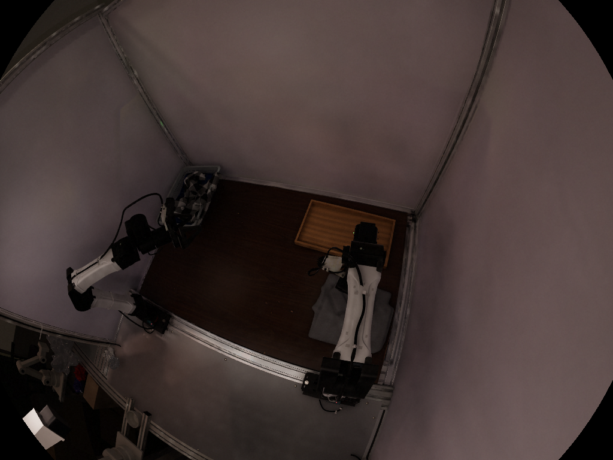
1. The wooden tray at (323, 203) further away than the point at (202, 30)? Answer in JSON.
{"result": true}
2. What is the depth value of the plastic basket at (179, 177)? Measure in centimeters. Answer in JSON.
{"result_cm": 112.6}
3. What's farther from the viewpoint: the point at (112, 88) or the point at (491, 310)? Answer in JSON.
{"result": "point at (112, 88)"}
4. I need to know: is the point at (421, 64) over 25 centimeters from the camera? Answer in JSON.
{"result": true}
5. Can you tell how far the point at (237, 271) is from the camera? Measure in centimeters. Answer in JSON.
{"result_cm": 91.4}
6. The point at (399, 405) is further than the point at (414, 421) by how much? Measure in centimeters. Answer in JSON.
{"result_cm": 13.9}
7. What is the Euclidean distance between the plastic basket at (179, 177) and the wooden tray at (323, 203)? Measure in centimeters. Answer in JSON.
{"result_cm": 78.9}
